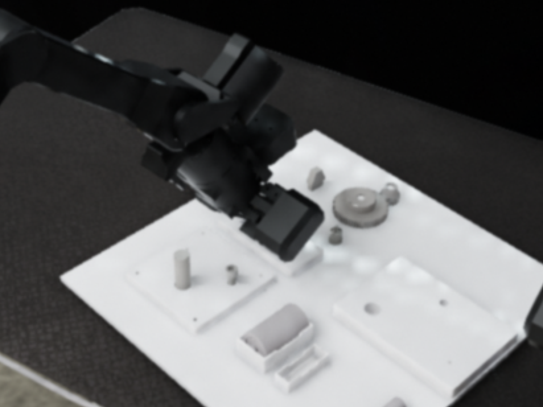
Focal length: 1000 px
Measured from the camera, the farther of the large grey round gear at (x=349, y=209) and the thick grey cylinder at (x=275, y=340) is the large grey round gear.
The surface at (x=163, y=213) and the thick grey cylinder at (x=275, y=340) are 25.5 cm apart.
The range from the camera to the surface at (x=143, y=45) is 140.4 cm.
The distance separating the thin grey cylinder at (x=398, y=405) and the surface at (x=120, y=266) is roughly 33.3 cm.
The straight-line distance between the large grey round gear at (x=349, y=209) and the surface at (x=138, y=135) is 29.7 cm.
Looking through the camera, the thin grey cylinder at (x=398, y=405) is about 89.8 cm away.
